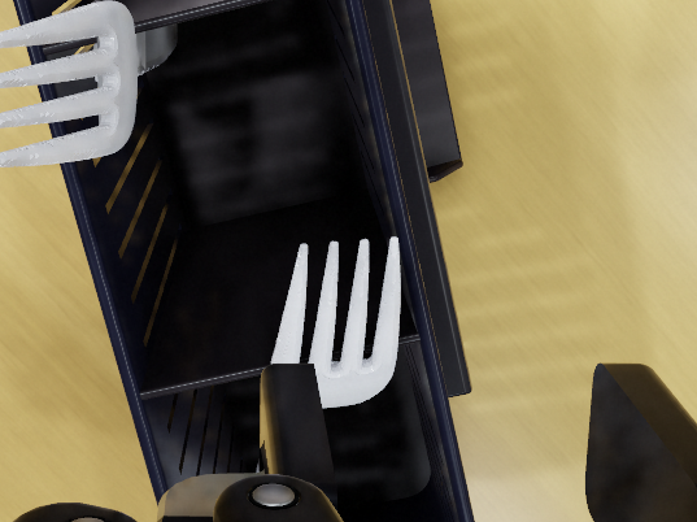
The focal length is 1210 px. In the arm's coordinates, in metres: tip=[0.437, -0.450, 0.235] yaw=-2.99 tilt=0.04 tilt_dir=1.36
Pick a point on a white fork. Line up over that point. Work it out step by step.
White fork: pixel (109, 22)
Where the gripper would land: (352, 136)
Gap right in the image ≈ -0.050 m
Gap up in the image ≈ 0.050 m
Image right, in the arm's axes = (cos(yaw), sin(yaw)) = (cos(-2.99), sin(-2.99)) = (-0.989, -0.151)
Image up, in the arm's axes = (-sin(yaw), cos(yaw)) = (0.151, -0.989)
Move = gap right × image right + gap up × image up = -0.050 × (-0.989, -0.151) + 0.050 × (0.151, -0.989) = (0.057, -0.042) m
New position = tip + move = (0.437, -0.450) + (0.057, -0.042) = (0.494, -0.492) m
Distance to move = √(0.057² + (-0.042)²) = 0.071 m
Lined up to begin with (within 0.02 m)? 0.071 ≥ 0.02, so no
